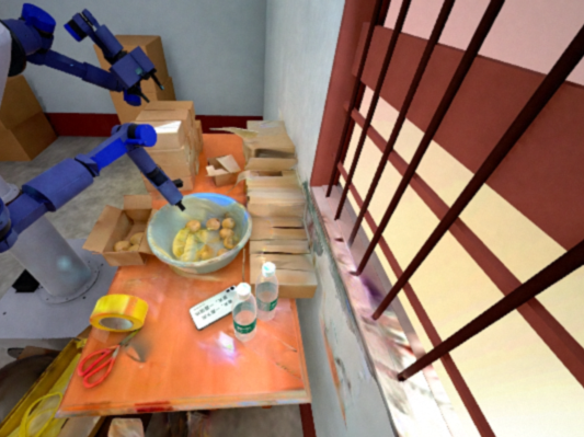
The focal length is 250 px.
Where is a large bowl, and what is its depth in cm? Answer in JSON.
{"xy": [163, 242], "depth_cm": 84.5}
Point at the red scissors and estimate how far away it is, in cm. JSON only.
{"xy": [86, 378], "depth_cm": 59.1}
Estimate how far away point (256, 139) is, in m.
1.069
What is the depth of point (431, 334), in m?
0.372
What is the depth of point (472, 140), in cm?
29.5
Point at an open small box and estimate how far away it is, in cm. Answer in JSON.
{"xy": [225, 173], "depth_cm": 113.8}
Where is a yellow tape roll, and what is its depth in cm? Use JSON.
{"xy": [112, 306], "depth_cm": 61.0}
